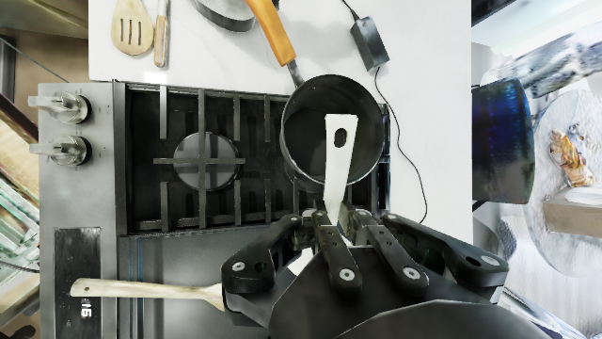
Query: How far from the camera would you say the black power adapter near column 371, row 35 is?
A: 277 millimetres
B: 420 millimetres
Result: B: 420 millimetres
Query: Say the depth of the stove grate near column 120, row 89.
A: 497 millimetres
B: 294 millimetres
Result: B: 294 millimetres
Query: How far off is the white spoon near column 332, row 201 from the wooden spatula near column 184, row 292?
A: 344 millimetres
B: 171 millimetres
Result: A: 344 millimetres
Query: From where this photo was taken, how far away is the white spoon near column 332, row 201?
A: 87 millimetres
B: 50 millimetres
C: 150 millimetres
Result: C: 150 millimetres
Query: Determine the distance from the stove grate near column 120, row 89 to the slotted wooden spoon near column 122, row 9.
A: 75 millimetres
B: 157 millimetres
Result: B: 157 millimetres
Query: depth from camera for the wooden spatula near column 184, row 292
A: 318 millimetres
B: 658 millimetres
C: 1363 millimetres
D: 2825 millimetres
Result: A: 318 millimetres
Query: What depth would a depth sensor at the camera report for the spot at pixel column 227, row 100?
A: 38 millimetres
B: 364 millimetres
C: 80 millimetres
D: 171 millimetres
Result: B: 364 millimetres
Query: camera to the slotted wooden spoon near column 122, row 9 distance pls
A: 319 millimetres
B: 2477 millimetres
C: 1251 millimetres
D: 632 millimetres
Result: A: 319 millimetres
